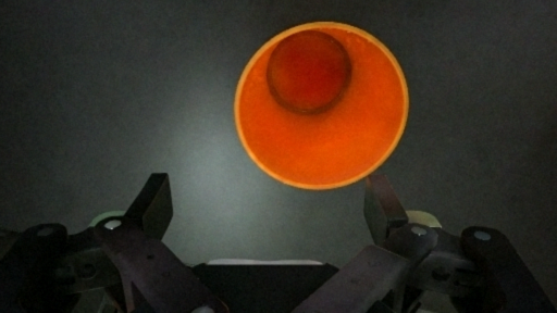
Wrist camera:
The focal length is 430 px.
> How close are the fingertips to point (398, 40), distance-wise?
0.129 metres.
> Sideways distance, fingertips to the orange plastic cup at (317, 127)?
Right: 0.027 metres.
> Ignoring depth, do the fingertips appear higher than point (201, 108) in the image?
No.
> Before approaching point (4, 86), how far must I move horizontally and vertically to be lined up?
Left: 0.168 metres, up: 0.022 metres.
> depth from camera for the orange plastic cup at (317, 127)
0.254 metres.
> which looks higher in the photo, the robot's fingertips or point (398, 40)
Point (398, 40).
